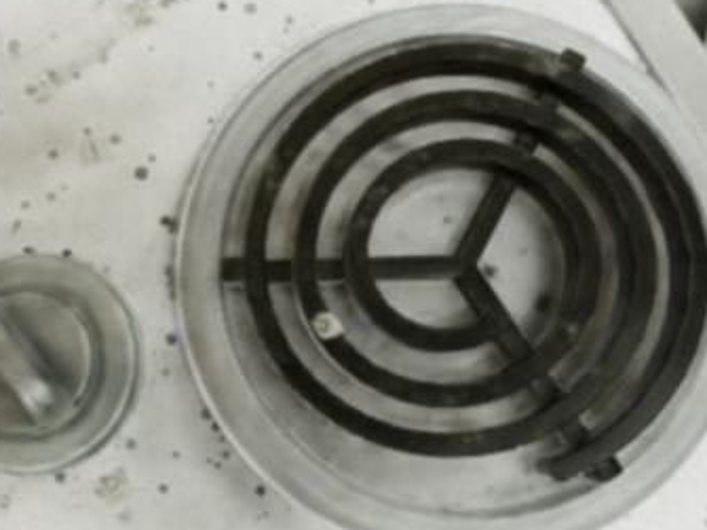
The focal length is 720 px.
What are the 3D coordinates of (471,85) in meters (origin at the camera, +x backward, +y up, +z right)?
(-0.188, 0.043, 0.026)

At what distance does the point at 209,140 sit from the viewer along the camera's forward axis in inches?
7.17

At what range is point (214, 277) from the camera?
0.163m

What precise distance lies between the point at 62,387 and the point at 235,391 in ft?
0.129

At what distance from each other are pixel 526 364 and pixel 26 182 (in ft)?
0.419

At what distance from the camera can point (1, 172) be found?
0.173m

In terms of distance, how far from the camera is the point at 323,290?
0.567 feet

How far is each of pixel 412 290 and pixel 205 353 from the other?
51 millimetres

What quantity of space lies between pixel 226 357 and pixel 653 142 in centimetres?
10.7

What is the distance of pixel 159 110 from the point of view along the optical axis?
182mm

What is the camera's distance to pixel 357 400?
0.555 feet

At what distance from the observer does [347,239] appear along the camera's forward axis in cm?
16.4

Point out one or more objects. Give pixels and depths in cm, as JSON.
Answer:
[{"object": "hob knob", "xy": [45, 349], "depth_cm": 15.6}]

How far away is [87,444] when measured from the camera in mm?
158

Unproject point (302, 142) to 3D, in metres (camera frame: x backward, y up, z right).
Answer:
(-0.167, 0.027, -0.014)
